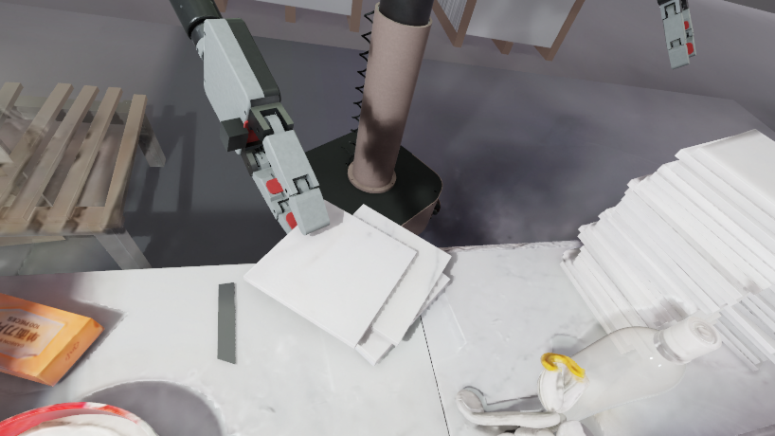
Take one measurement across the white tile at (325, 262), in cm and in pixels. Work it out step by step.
Physical size ~ 15.0 cm
Opposite edges: (284, 236), (385, 300)
Size in the image = sqrt((385 - 284)**2 + (300 - 236)**2) = 120 px
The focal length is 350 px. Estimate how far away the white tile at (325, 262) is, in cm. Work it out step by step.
Distance = focal length * physical size / size in the image = 350 * 15.0 / 120 = 43.8 cm
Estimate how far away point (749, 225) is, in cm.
33.1
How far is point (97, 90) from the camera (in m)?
1.29
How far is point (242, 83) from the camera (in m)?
0.40
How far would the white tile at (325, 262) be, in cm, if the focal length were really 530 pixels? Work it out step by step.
Distance = focal length * physical size / size in the image = 530 * 15.0 / 120 = 66.2 cm
